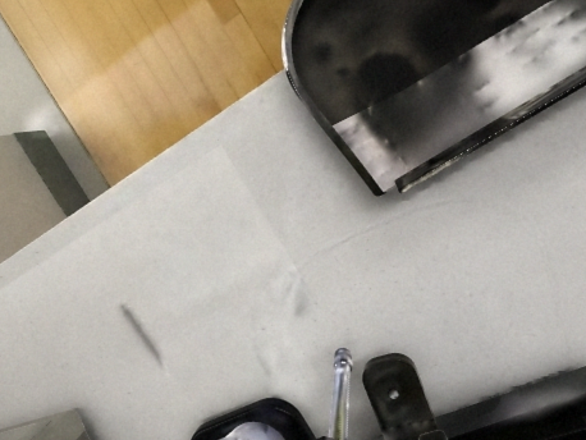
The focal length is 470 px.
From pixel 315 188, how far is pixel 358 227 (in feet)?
0.139

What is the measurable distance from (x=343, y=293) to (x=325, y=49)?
0.582 ft

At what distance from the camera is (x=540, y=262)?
32.9 cm

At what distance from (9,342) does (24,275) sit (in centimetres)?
7.7

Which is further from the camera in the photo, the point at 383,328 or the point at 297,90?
the point at 383,328

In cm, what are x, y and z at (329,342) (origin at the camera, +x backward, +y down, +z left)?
(-37.6, 9.7, -2.8)

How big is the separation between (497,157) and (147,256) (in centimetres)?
27.7

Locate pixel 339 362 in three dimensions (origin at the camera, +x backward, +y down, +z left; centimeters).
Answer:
(-29.5, 8.9, -2.8)

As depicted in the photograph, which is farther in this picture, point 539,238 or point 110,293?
point 110,293

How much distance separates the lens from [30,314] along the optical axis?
43.6 cm

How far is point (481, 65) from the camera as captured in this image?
0.278 meters

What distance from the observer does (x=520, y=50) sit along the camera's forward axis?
273mm

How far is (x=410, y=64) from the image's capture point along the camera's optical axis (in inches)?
11.28

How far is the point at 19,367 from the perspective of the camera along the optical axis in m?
0.455

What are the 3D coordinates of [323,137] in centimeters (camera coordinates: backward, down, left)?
(-33.9, -5.9, -2.1)

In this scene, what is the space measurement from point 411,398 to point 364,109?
0.640 feet

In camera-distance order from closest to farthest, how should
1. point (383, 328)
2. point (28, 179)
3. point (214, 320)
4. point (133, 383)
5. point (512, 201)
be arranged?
point (512, 201) → point (383, 328) → point (214, 320) → point (133, 383) → point (28, 179)

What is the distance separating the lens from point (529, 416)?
31.8 centimetres

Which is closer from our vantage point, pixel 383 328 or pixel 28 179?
pixel 383 328

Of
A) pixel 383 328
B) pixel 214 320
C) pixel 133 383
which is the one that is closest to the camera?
pixel 383 328

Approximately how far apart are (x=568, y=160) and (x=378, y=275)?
14.5cm

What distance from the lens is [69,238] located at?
1.331 ft

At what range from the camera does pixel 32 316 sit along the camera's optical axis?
436 millimetres
